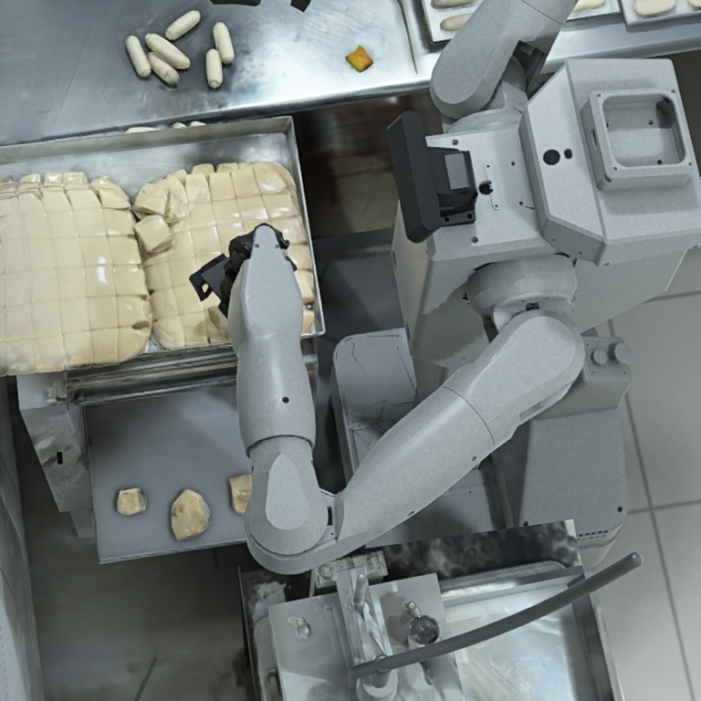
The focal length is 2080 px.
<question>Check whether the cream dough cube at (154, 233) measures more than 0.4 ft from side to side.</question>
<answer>no</answer>
